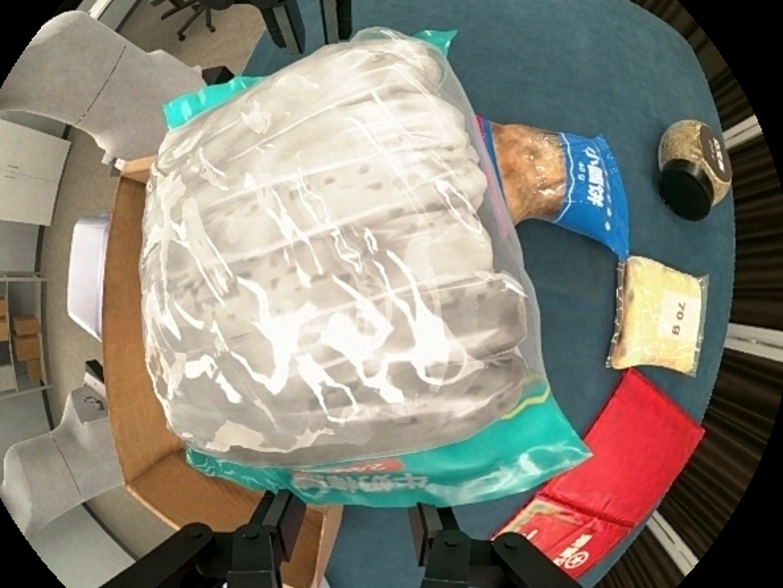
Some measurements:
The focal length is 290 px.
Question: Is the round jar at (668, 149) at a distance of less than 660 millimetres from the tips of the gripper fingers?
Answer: Yep

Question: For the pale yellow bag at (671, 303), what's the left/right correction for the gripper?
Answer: Right by 287 millimetres

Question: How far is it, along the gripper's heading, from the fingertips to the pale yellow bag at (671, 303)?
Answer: 65 millimetres

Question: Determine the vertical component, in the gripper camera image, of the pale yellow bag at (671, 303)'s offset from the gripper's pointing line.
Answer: Up by 79 millimetres

